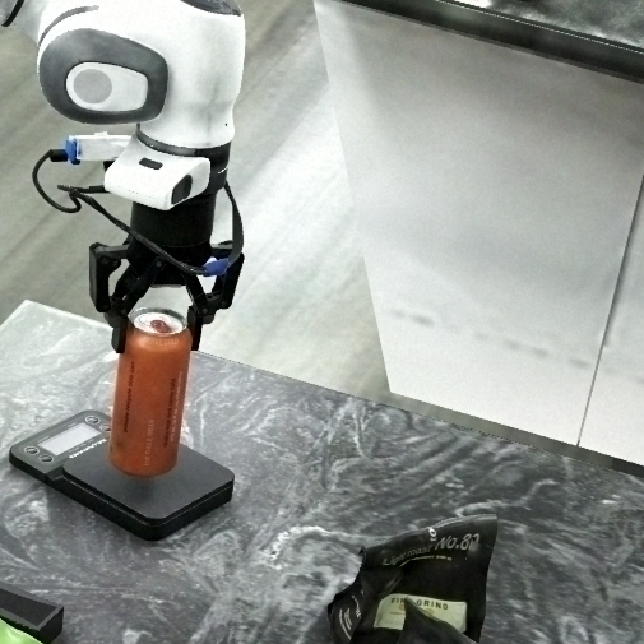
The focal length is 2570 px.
- Tell me the distance from the camera to the orange can at [148, 367]. (in meters) Round it.
- 2.4 metres
- distance camera the black kitchen scale at [64, 459]
(in meters) Round it.
- 2.5 metres
- width check, the orange can at [148, 367] vs 0.16 metres: is it wider
Reply YES or NO.
- NO
